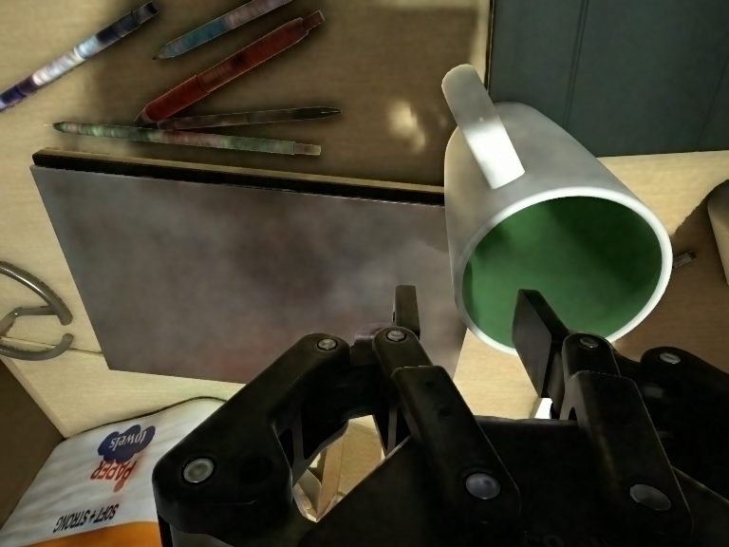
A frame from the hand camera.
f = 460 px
Relative to the camera, the green pencil at (202, 141) sits at a depth of 0.331m.
Relative to the camera, the metal paper towel holder at (60, 309) sits at a depth of 0.448m.
Relative to the camera, the point at (428, 233) sits at a depth of 0.347m.
Relative to the camera, the dark pencil at (308, 113) sits at a depth of 0.314m.
Relative to the camera, the red pen at (274, 39) sits at a depth of 0.284m.
